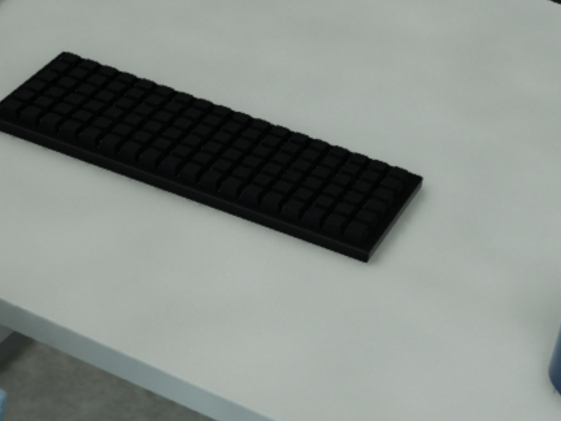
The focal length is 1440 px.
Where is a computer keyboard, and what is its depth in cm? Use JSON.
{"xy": [172, 155], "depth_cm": 122.8}
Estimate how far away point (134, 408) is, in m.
2.041
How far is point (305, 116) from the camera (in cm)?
133.8
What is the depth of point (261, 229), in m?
1.203
